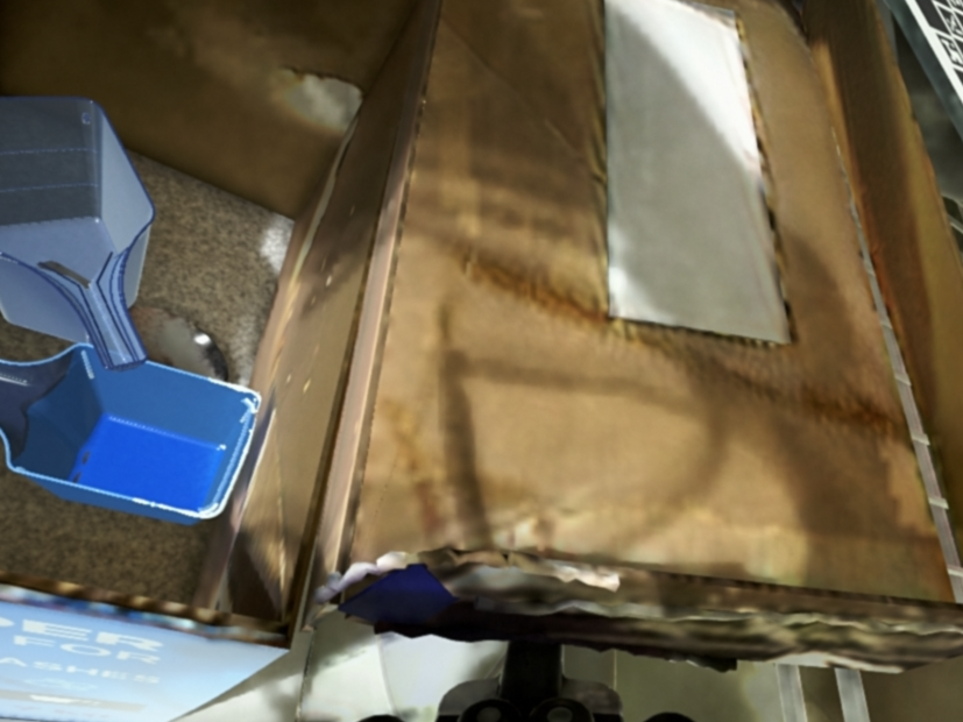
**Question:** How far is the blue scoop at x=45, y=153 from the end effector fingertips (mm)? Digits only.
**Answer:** 314

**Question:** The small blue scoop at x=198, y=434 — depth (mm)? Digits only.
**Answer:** 348

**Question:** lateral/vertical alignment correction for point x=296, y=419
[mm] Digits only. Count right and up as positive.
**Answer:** -83, +32

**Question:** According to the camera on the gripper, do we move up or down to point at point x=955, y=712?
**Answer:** down

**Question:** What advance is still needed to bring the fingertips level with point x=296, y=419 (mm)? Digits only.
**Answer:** 72

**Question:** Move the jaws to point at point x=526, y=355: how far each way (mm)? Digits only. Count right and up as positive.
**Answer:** -3, +65

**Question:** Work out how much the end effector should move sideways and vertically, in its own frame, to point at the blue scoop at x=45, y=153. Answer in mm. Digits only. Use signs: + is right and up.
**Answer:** -225, +118

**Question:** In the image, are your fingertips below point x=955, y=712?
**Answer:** no

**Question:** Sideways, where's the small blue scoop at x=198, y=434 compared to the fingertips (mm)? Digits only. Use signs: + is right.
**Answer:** -172

